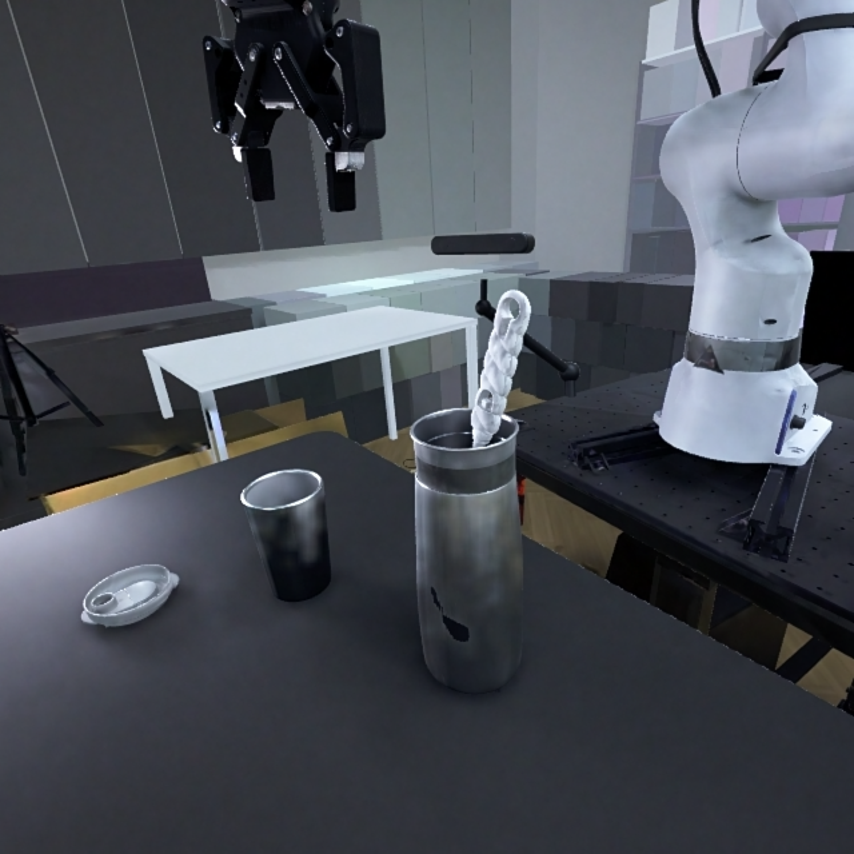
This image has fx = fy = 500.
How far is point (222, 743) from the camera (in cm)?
40.3
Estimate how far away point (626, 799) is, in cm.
34.5
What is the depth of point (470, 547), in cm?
37.3
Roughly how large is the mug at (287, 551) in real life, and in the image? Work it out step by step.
Real size ~ 14.3 cm
Opposite edges: (281, 471), (292, 601)
Size in pixels = sqrt((292 - 281)**2 + (601 - 471)**2) = 130 px
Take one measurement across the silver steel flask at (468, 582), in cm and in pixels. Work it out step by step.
Real size ~ 24.0 cm
Opposite edges: (463, 408), (472, 693)
Size in pixels = sqrt((472 - 463)**2 + (693 - 408)**2) = 285 px
